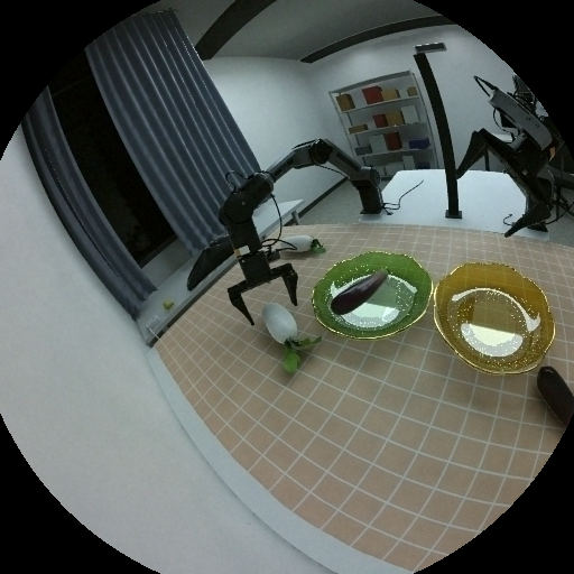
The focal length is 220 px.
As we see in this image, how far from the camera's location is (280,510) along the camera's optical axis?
0.603 feet

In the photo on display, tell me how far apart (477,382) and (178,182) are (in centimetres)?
142.9

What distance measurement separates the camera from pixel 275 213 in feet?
4.26

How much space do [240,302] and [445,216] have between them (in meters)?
0.66

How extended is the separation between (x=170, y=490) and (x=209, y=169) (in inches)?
57.59

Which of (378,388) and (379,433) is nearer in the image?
(379,433)

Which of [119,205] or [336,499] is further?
[119,205]

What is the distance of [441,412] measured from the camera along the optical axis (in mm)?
211

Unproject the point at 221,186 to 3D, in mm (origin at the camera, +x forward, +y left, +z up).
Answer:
(1247, 423, 647)

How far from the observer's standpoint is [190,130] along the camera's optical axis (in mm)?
1007

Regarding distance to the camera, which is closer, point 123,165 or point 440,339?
point 440,339

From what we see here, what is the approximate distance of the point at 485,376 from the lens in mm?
206

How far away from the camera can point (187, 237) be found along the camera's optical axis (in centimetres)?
116.5

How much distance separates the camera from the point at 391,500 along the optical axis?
0.490 feet

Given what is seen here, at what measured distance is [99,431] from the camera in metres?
0.13

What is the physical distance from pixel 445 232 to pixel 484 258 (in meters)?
0.15

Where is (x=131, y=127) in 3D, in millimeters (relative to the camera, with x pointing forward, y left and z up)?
(739, 860, 885)
